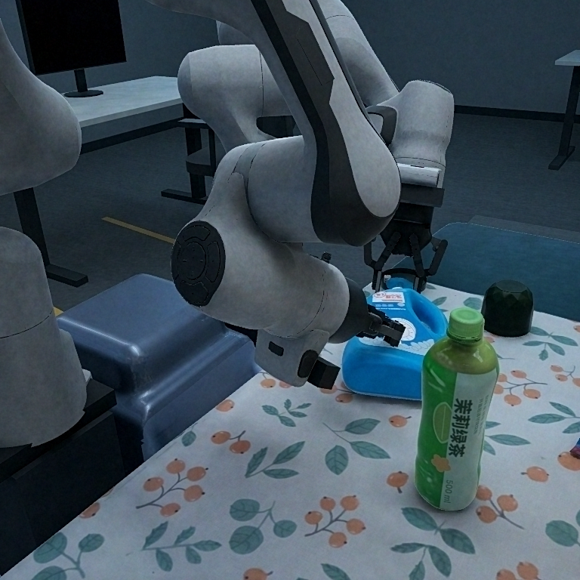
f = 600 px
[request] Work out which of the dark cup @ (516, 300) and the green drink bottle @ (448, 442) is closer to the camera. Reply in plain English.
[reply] For the dark cup @ (516, 300) versus the green drink bottle @ (448, 442), closer to the camera is the green drink bottle.
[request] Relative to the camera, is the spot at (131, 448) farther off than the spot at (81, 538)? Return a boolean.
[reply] true
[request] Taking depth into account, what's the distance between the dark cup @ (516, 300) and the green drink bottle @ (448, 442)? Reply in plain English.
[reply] The actual distance between the dark cup @ (516, 300) and the green drink bottle @ (448, 442) is close to 387 millimeters.
